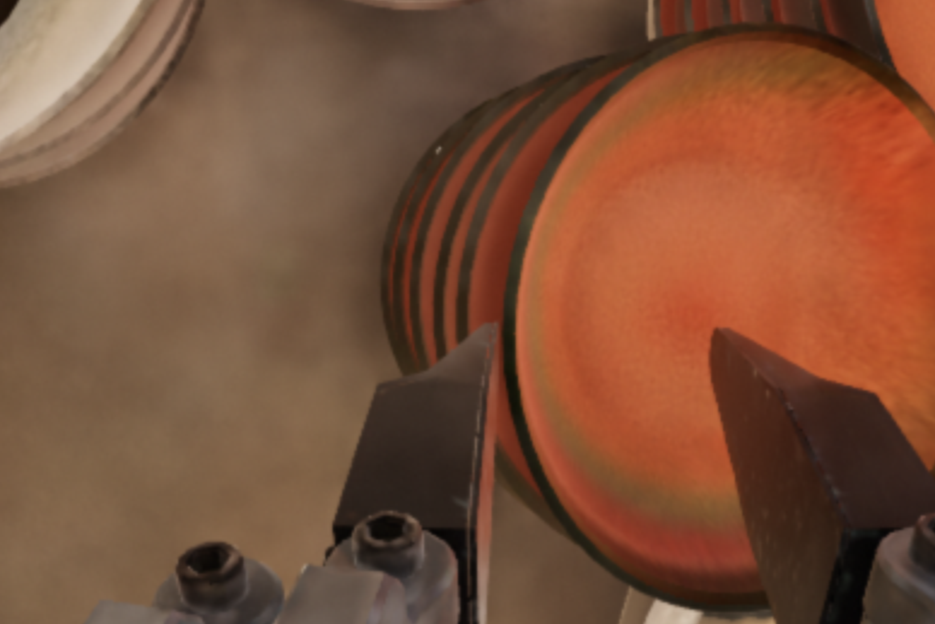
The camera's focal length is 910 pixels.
pixel x=859, y=321 left-right offset from the gripper axis - right by 7.3 cm
EE-frame vertical error pixel x=18, y=128 - up by 2.9 cm
camera range to pixel x=18, y=128 - 16.1 cm
fingertip plane to pixel x=859, y=321 - 8.5 cm
pixel x=18, y=128 left-right offset from the gripper axis - left by 11.8 cm
